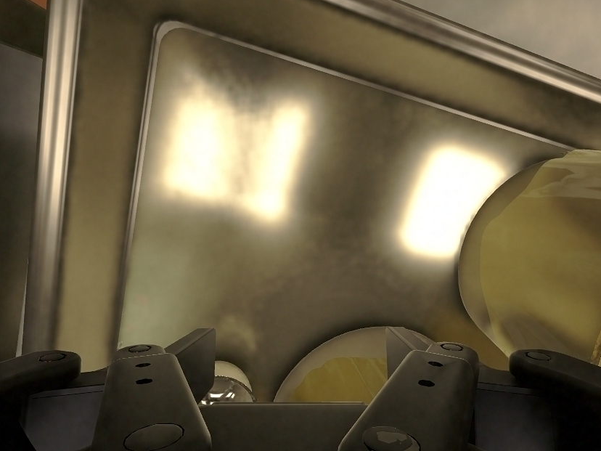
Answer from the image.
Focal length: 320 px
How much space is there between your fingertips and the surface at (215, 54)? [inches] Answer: 6.8 inches
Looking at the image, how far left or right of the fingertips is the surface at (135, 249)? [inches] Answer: 4.4 inches to the left
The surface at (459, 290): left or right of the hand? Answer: right
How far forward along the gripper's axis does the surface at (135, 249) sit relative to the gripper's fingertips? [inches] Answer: 3.0 inches
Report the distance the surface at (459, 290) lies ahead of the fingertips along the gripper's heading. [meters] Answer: 0.128 meters
